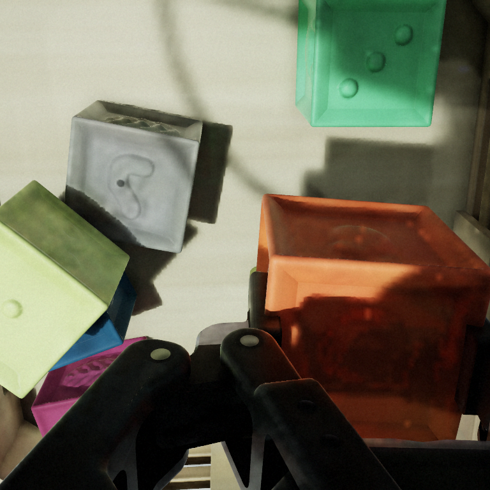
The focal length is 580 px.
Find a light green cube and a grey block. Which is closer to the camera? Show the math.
Light green cube: pixel (0, 282), depth ≈ 21.4 cm
Grey block: pixel (113, 180), depth ≈ 25.6 cm
Comparison: 21.4 < 25.6
Closer to the camera: light green cube
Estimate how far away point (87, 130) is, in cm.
24.7
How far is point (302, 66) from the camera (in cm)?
28.6
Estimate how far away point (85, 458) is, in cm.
8.8
